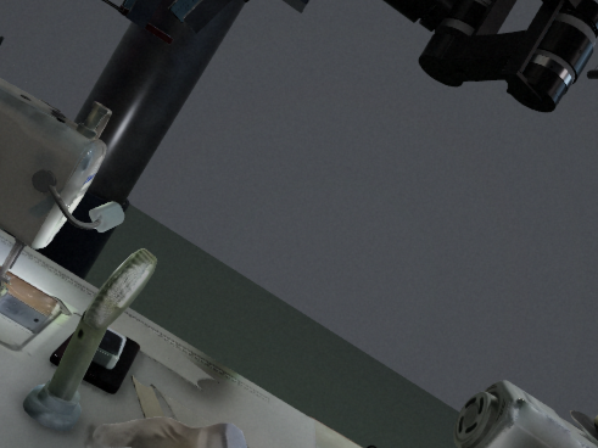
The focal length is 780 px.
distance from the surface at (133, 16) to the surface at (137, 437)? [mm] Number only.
472
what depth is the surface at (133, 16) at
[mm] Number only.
918
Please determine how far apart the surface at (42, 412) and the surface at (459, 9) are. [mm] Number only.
923
